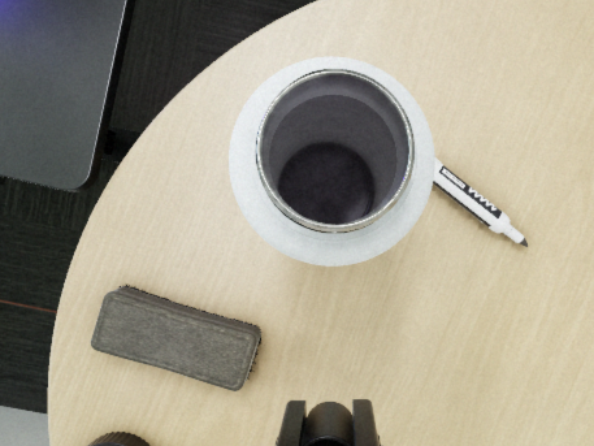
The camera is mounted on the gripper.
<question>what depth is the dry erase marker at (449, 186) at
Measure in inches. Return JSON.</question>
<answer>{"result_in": 14.9}</answer>
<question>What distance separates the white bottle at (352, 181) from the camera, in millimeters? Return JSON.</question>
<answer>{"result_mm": 389}</answer>
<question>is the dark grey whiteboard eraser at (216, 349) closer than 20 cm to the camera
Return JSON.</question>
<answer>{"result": false}</answer>
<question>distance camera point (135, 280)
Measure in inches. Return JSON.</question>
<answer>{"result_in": 16.1}</answer>
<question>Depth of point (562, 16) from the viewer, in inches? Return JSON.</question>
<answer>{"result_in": 15.4}</answer>
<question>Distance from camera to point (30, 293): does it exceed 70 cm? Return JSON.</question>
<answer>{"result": true}</answer>
